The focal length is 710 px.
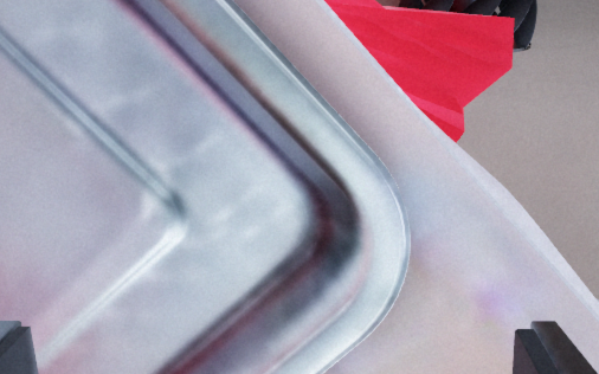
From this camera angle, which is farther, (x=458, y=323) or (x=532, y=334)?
(x=458, y=323)

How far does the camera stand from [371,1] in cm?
41.6

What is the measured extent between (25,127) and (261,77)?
0.061 meters

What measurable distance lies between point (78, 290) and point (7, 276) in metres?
0.018

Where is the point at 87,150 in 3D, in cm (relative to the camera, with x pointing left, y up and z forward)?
(5.1, 0.9, 17.5)

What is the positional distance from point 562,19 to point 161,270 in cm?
84.7

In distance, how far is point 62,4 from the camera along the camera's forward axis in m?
0.164

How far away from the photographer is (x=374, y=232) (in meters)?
0.164

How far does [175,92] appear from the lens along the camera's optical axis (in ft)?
0.562

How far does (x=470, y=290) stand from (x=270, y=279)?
54 millimetres

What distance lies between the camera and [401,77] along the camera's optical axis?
1.645ft

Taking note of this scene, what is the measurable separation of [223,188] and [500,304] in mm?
82

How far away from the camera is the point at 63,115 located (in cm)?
17.2

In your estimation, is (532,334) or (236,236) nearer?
(532,334)

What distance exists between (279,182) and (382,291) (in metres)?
0.037

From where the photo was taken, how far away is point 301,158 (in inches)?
6.54

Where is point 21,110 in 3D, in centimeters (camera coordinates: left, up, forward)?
(6.6, 1.8, 17.1)

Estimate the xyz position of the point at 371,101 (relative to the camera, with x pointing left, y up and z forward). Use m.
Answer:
(-0.018, 0.021, 0.173)

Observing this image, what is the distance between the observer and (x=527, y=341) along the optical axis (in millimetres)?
111

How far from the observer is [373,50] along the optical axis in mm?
545
